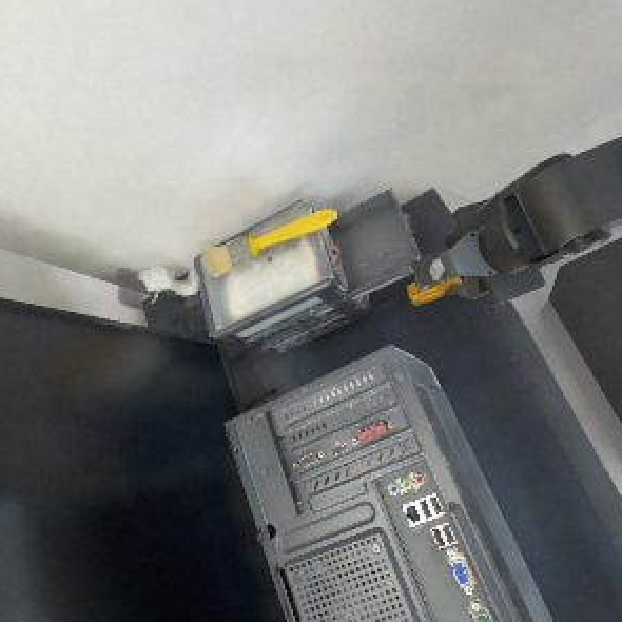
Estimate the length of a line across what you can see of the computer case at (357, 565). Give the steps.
Actual size ≈ 22.3 cm
Edges: (278, 592), (503, 517)
Size in pixels = √((503 - 278)² + (592 - 517)²) = 237 px
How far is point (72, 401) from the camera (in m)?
0.362
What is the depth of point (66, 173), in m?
0.406
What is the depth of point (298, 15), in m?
0.352
